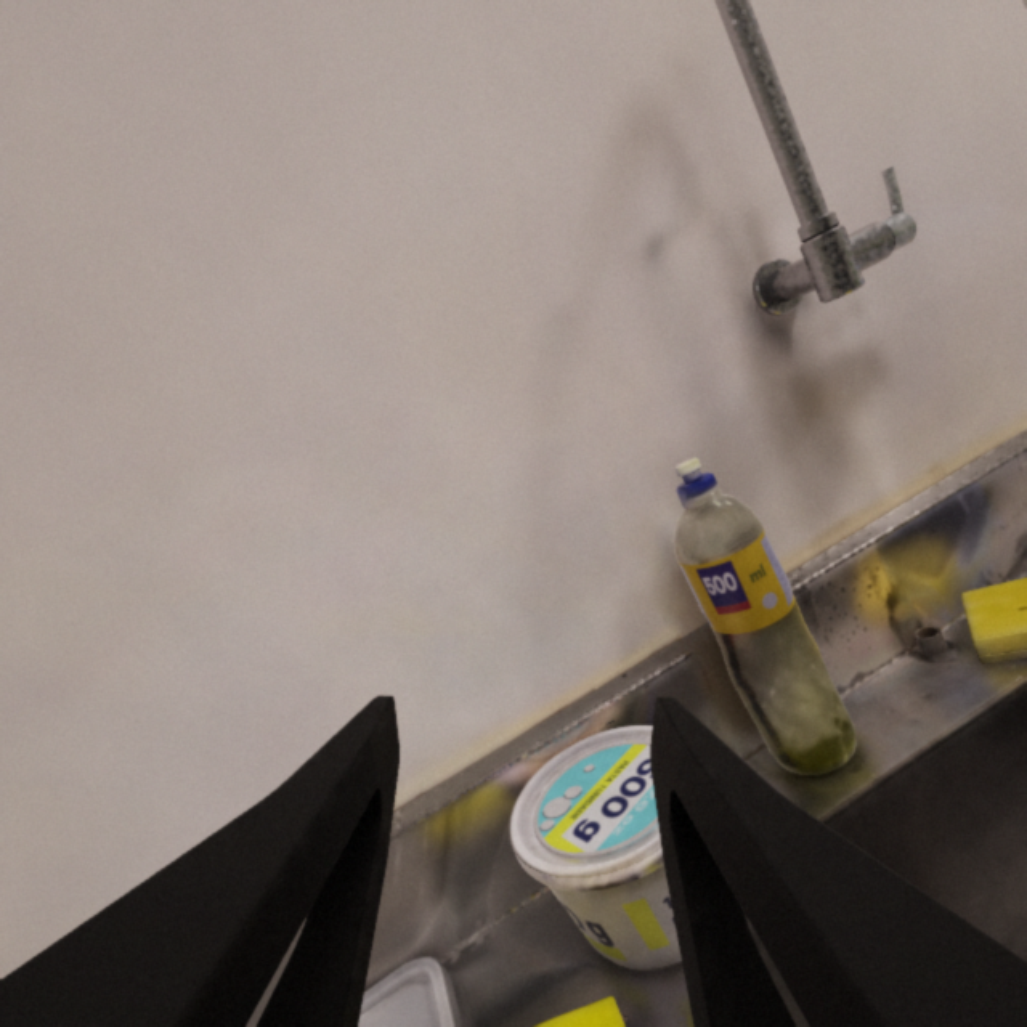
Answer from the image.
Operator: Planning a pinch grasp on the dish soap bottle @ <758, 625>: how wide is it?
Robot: To grasp the dish soap bottle @ <758, 625>, the gripper must open about 55 mm.
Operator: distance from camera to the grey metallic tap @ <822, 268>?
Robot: The grey metallic tap @ <822, 268> is at a depth of 411 mm.
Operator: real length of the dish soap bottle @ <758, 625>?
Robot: The longest side of the dish soap bottle @ <758, 625> is approximately 191 mm.
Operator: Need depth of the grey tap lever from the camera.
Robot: Measured from the camera, the grey tap lever is 417 mm away.
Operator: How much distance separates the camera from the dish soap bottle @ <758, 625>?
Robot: Relative to the camera, the dish soap bottle @ <758, 625> sits at a depth of 409 mm.
